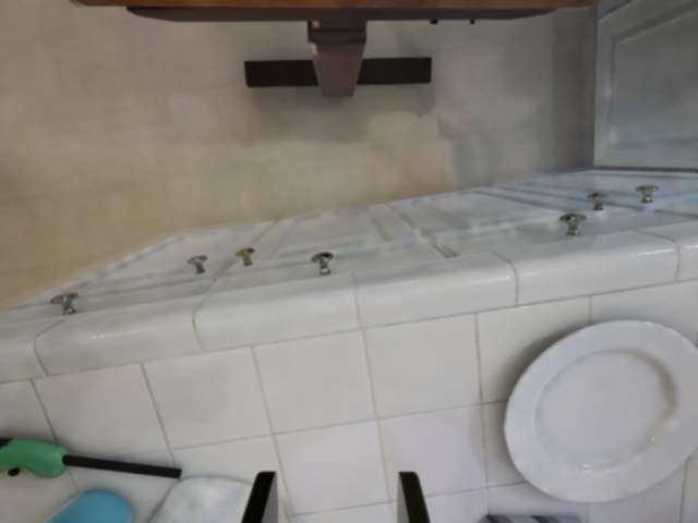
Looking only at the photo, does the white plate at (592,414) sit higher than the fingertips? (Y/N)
Y
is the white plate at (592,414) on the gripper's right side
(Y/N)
Y
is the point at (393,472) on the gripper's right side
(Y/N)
Y
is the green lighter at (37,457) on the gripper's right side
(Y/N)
N
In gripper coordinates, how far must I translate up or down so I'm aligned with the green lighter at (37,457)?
15.7 cm down
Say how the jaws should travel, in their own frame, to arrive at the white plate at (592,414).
26.1 cm right; 12.7 cm down; 24.5 cm forward
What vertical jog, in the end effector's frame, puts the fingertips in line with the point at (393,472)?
20.1 cm down
